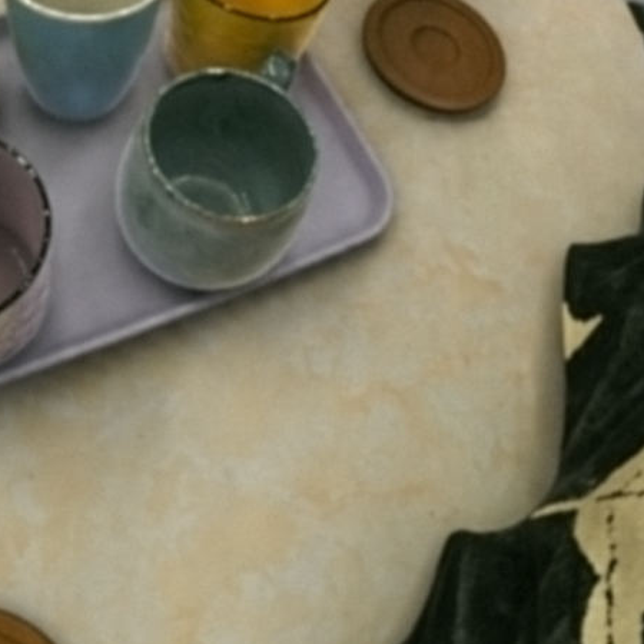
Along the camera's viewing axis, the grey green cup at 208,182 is 35.9 cm out.
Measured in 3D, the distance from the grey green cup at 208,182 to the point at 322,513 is 19.5 cm.
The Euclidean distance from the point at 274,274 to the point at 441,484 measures 15.5 cm.
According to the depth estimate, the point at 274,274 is 34.7 cm from the camera.
